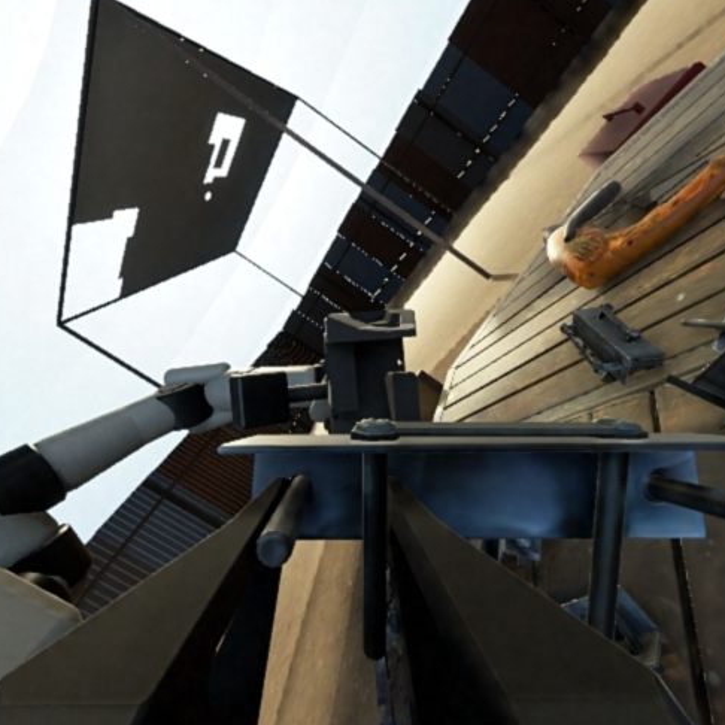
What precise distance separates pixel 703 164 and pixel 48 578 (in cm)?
98.0

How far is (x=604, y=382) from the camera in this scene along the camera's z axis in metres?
0.437

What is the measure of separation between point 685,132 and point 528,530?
2.684 feet

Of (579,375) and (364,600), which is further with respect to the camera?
(579,375)

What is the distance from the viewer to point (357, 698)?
1.422m

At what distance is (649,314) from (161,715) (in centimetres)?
55.9

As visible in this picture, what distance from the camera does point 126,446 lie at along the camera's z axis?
1.528 feet

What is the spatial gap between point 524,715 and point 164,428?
57.1cm

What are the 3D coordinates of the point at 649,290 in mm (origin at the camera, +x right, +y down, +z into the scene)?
(360, -89, 474)

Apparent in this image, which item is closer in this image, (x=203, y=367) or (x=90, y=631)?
(x=90, y=631)

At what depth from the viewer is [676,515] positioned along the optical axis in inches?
4.82

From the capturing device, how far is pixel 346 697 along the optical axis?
147.9 cm

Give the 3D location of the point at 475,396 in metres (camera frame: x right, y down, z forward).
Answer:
(0.214, 0.070, 0.701)

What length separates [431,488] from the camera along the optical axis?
117 mm

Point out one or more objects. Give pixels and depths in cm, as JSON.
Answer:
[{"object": "grey bracket", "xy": [561, 464], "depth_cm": 12.2}]

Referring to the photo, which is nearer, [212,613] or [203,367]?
[212,613]

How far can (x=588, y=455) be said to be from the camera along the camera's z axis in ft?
0.403

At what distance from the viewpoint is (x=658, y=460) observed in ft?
0.409
